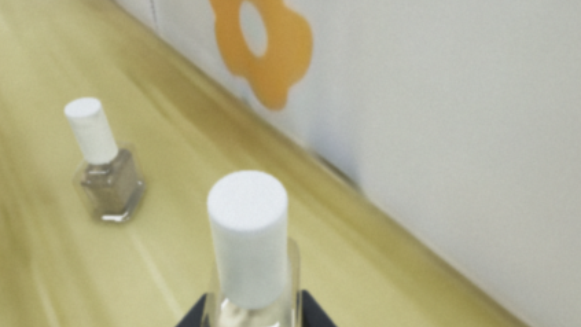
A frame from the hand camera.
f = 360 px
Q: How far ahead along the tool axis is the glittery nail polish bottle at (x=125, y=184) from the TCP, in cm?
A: Along the gripper's pointing direction, the glittery nail polish bottle at (x=125, y=184) lies ahead of the fingertips by 9.3 cm.
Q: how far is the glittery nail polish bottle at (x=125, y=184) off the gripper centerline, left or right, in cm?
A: The sideways correction needed to align the end effector with the glittery nail polish bottle at (x=125, y=184) is 7.0 cm left.
